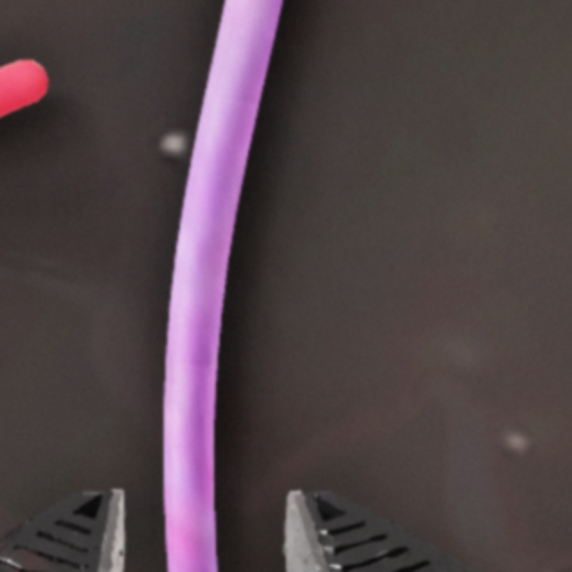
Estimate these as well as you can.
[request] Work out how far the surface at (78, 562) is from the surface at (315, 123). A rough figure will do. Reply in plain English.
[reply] The actual distance between the surface at (78, 562) and the surface at (315, 123) is close to 0.06 m.
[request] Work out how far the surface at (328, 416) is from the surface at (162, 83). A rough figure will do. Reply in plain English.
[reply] The actual distance between the surface at (328, 416) and the surface at (162, 83) is close to 0.05 m.
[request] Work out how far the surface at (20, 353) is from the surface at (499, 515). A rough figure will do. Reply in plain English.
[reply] The actual distance between the surface at (20, 353) and the surface at (499, 515) is close to 0.07 m.
